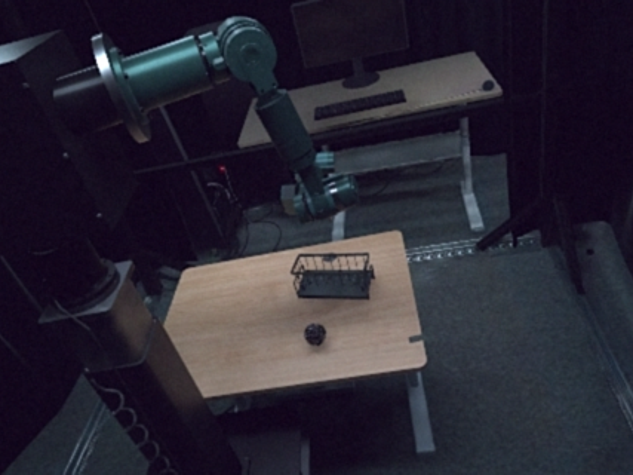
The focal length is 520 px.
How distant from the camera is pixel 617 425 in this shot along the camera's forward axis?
1740mm

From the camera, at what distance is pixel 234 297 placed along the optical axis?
170.5cm

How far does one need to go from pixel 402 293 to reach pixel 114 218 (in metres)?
0.914

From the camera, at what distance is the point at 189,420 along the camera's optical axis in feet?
3.907

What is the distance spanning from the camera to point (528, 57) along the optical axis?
2.096 meters

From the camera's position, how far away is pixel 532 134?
228.5cm

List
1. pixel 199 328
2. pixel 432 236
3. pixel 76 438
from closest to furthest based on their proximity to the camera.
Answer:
pixel 199 328 < pixel 76 438 < pixel 432 236

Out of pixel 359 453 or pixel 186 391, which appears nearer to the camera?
pixel 186 391

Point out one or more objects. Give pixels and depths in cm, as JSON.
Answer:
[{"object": "dark grey stand", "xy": [320, 291], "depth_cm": 160.4}]

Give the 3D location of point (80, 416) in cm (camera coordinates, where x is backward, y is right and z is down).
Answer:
(-230.4, -103.7, 78.6)

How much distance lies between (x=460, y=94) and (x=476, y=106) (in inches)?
5.76

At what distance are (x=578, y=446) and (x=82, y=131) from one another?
173.7cm

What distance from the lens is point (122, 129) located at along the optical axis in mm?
2634

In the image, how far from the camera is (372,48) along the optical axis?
8.536 ft

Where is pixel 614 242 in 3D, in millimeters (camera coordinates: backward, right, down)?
(-2434, 1379, 24)

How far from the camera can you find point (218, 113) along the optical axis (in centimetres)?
314.2

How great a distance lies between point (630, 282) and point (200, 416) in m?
1.884

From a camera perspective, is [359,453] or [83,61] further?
[83,61]
